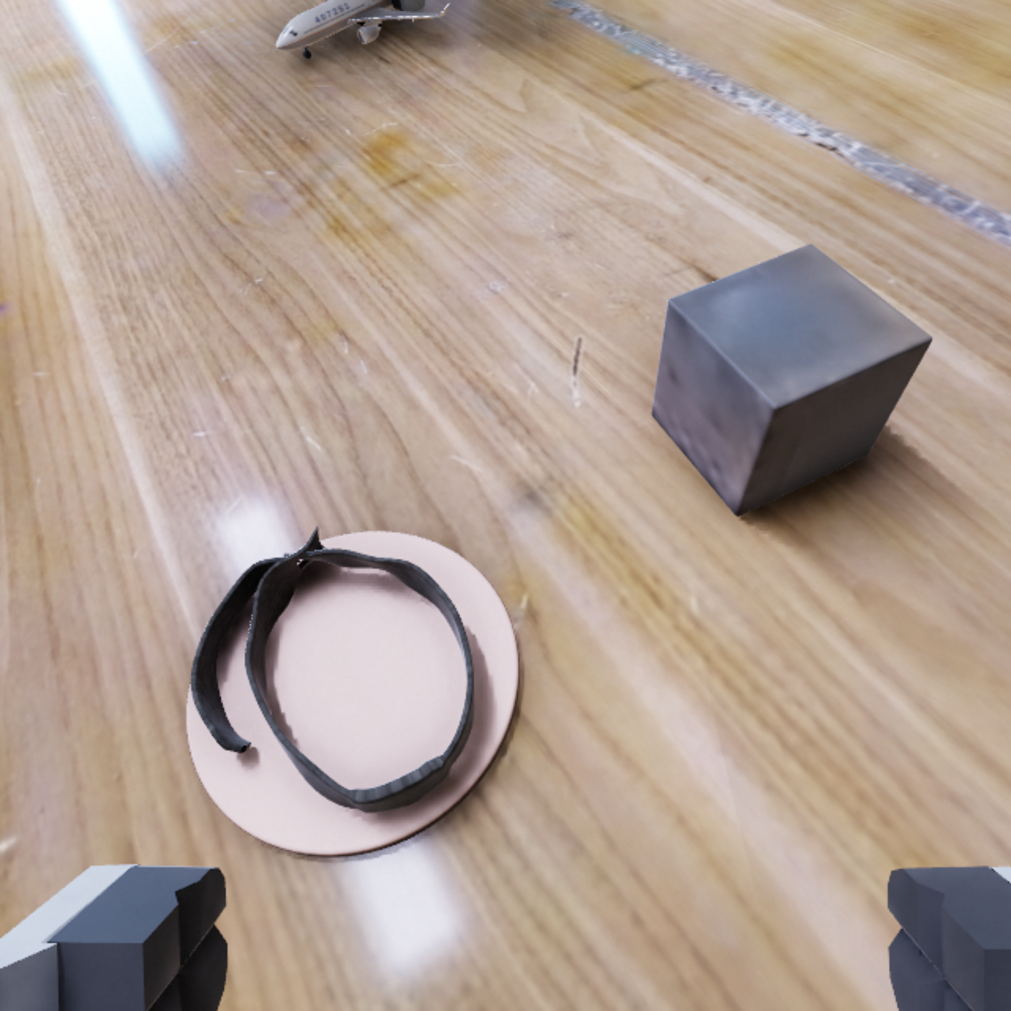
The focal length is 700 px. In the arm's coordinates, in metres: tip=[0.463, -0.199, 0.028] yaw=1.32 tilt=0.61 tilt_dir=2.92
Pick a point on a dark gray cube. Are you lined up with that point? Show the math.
Dark gray cube: at (747, 400)
Going straight down, the gripper lands at: (558, 953)
Error right in the picture ≈ 0.058 m
Error up in the picture ≈ 0.131 m
Picture right, in the arm's axes = (cos(yaw), sin(yaw)) = (cos(1.32), sin(1.32)) = (0.248, 0.969)
Picture up, in the arm's axes = (-sin(yaw), cos(yaw)) = (-0.969, 0.248)
Move = error right · picture right + error up · picture up = 0.058 · (0.248, 0.969) + 0.131 · (-0.969, 0.248) = (-0.113, 0.089) m
New position = tip + move = (0.463, -0.199) + (-0.113, 0.089) = (0.350, -0.110) m
Distance to move = √((-0.113)² + 0.089²) = 0.144 m
Lined up (within 0.02 m)? 0.144 ≥ 0.02, so no
